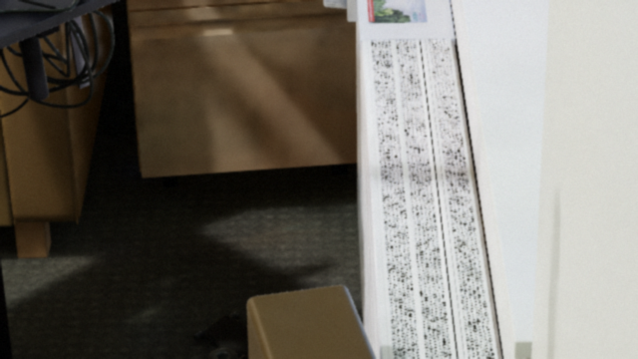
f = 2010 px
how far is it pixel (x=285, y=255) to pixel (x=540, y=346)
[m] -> 1.67 m
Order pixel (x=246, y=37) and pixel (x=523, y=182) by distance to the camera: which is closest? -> Pixel (x=523, y=182)
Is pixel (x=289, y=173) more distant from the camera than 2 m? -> Yes
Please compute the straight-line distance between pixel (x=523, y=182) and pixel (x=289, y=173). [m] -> 1.61 m
